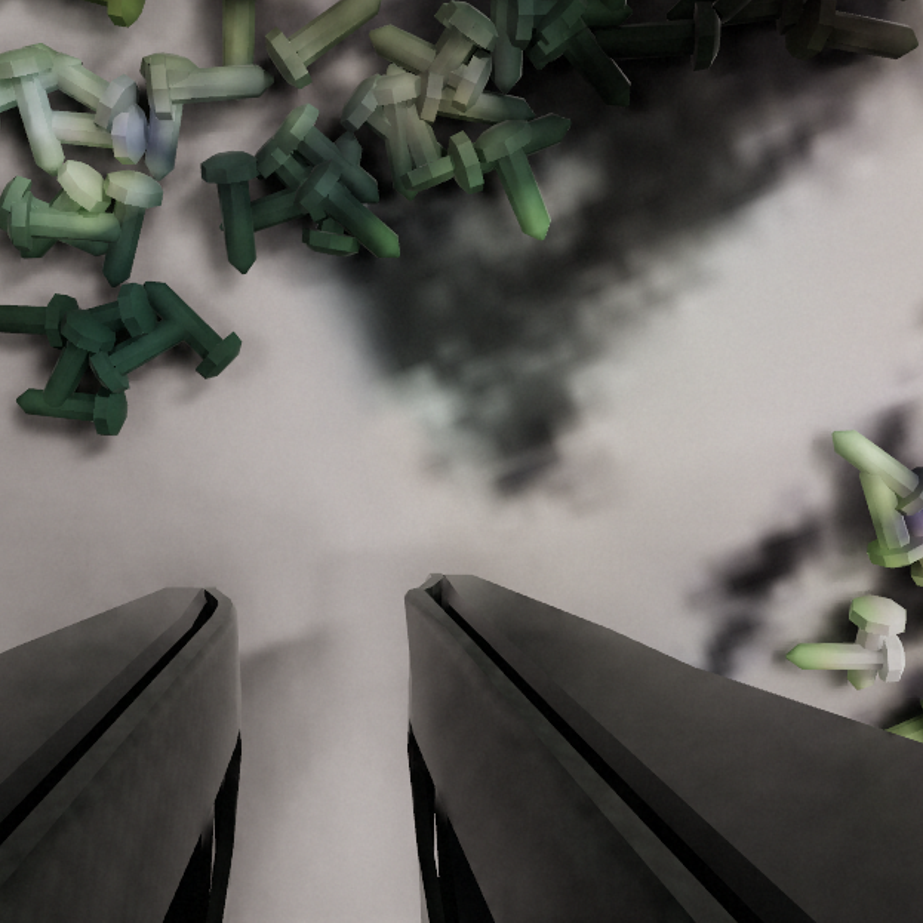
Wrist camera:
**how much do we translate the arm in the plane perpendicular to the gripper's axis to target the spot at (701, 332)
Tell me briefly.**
Shift it 0.031 m to the right and 0.022 m up.

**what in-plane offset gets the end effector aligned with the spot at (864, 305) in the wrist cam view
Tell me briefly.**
Shift 0.044 m to the right and 0.025 m up.

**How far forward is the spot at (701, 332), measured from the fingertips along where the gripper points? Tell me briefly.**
Roughly 0.019 m.

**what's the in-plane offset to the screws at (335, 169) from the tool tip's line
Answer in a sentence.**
The offset is 0.000 m to the right and 0.036 m up.

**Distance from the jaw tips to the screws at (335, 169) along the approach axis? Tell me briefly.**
Looks like 0.015 m.

